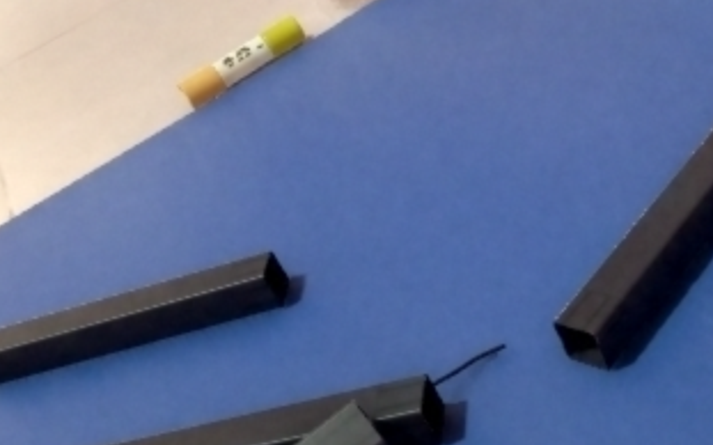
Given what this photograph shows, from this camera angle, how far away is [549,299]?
1.471ft

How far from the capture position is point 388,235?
538mm

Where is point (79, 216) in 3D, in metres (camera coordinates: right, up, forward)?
(-0.169, 0.003, 0.702)

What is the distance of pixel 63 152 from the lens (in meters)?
0.809

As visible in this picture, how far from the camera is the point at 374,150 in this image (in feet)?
2.004

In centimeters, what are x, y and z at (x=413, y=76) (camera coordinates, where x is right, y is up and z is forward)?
(3.6, 8.9, 66.1)

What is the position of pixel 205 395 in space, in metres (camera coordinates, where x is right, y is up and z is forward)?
(-0.067, -0.079, 0.501)

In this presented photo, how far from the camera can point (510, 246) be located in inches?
19.23

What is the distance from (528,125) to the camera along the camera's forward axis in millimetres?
563

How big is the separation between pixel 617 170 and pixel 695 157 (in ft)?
0.188

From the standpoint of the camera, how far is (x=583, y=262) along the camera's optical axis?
45.7 centimetres

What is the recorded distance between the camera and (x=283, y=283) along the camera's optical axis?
543mm

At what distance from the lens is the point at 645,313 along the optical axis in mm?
409
